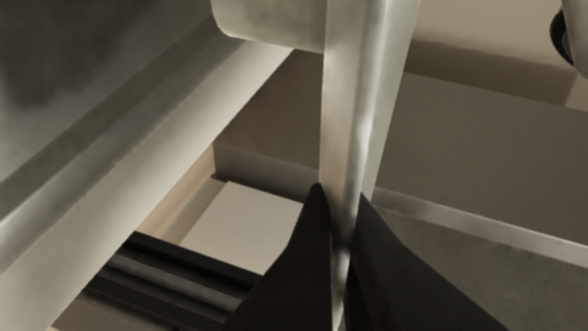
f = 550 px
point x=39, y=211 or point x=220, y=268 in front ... point x=39, y=211
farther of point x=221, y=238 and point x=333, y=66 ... point x=221, y=238
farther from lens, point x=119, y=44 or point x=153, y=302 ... point x=153, y=302
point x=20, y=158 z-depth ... 5.7 inches
